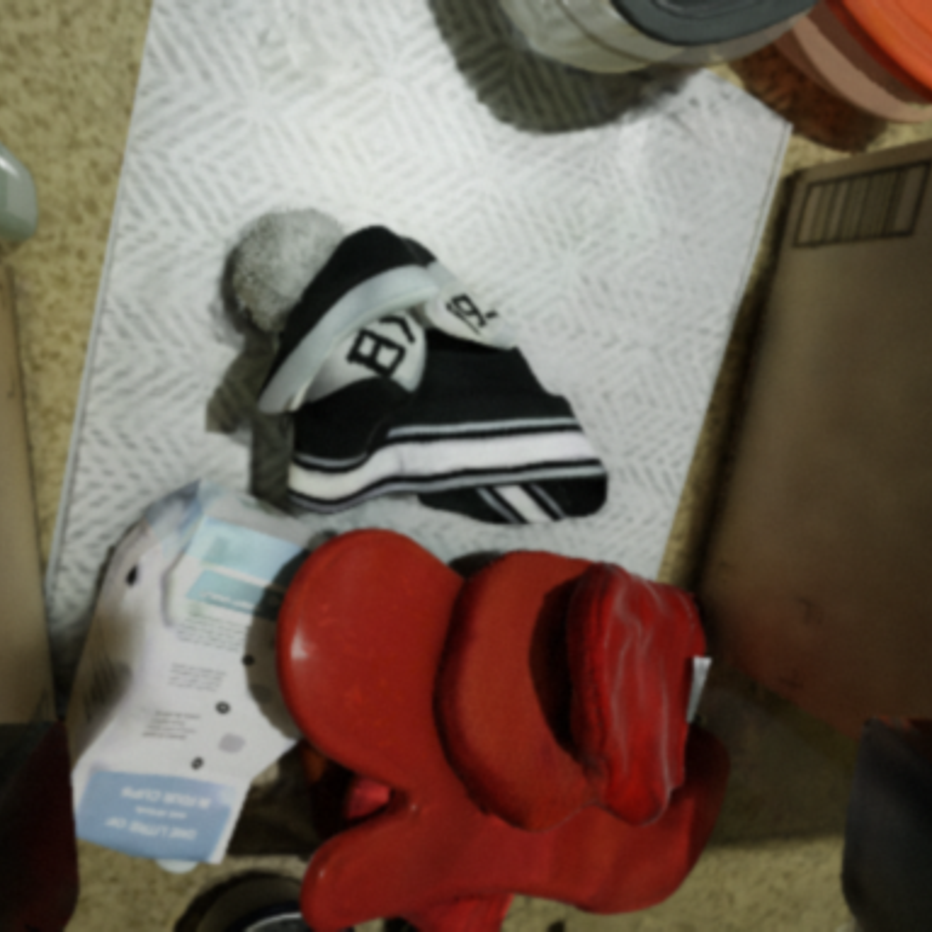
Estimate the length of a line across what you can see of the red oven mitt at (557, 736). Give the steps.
Actual size ≈ 14.0 cm
Edge pixels: (536, 832), (596, 563)
Size in the image = √((596 - 536)² + (832 - 563)²) = 276 px
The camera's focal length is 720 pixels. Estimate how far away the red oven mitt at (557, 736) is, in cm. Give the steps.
Depth = focal length · actual size / size in the image = 720 · 14.0 / 276 = 36.5 cm
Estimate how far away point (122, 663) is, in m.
0.349
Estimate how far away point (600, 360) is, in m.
0.440
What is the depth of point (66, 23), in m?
0.334
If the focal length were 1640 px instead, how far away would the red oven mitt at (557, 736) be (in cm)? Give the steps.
Depth = focal length · actual size / size in the image = 1640 · 14.0 / 276 = 83.2 cm
